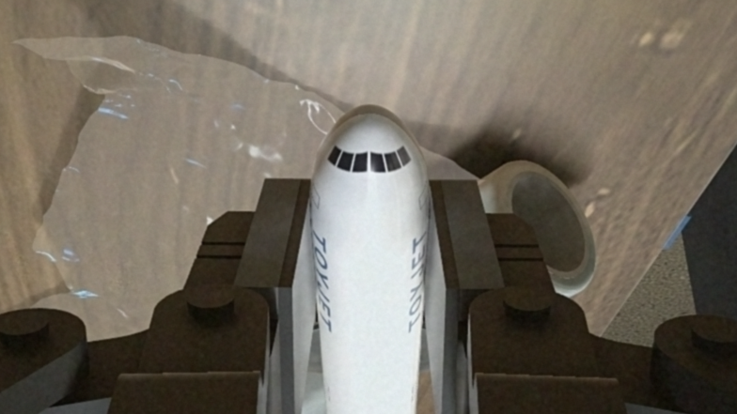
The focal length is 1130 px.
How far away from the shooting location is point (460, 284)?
0.413 ft

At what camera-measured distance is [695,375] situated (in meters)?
0.107

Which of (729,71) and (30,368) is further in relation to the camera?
(729,71)

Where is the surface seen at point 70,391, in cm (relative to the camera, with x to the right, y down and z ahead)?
(-2.9, 1.8, 11.1)

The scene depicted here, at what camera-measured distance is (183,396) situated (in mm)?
93

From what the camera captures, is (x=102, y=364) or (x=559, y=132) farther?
(x=559, y=132)

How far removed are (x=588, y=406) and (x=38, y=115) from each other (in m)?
0.265

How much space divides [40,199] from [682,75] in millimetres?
203

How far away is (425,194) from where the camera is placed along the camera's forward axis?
0.483 ft

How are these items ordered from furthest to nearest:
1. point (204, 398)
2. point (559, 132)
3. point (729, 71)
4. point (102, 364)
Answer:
1. point (559, 132)
2. point (729, 71)
3. point (102, 364)
4. point (204, 398)

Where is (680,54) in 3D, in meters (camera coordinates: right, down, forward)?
(0.084, -0.041, 0.305)

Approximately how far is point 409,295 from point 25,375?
0.067 meters

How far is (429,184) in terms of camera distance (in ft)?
0.510

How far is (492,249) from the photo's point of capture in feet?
0.442

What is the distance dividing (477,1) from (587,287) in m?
0.159

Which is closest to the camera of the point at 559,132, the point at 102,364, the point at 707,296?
the point at 102,364

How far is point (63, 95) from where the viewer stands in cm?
31.9

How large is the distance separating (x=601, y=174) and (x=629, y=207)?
0.022m

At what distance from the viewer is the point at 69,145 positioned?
1.114 feet

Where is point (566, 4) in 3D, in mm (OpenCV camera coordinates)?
(51, -52, 288)

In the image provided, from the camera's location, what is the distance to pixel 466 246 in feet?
0.444

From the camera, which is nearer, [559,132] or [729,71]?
[729,71]

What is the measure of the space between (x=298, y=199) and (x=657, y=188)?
23.3 centimetres
